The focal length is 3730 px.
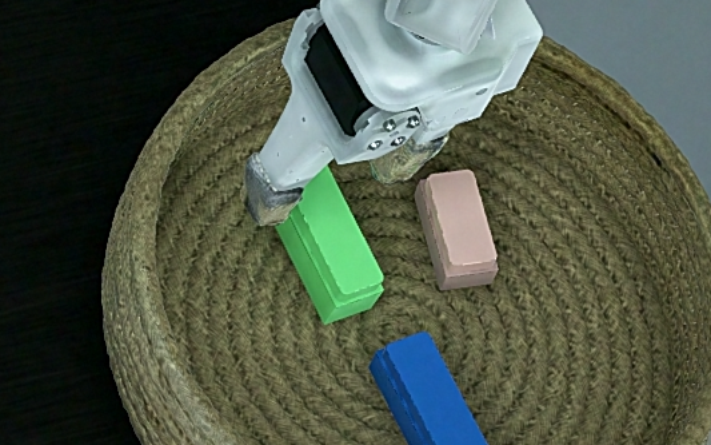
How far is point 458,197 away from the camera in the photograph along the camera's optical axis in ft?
4.171

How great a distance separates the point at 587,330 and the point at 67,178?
18.6cm

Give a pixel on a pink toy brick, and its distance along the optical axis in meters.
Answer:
(460, 225), 1.266 meters

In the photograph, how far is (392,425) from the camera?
4.076ft

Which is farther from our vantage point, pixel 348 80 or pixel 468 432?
pixel 468 432

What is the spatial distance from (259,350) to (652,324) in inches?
5.61

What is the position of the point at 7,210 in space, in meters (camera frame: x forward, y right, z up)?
(1.250, -0.117, 0.004)

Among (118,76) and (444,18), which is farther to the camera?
(118,76)

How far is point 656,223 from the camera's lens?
4.221 feet

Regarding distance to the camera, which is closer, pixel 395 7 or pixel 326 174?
pixel 395 7

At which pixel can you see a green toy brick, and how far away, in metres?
(348,290), 1.237 metres

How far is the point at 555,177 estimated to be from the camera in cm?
130.8

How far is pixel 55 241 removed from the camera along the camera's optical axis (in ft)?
4.097

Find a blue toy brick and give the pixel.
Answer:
(415, 410)

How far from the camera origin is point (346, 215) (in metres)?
1.249

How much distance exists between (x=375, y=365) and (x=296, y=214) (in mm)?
57

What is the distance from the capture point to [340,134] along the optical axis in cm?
116.5

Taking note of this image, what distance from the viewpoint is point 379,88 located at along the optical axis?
1139 mm

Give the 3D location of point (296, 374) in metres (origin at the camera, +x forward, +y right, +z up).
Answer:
(1.242, -0.020, -0.051)

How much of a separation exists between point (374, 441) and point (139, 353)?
0.094 metres
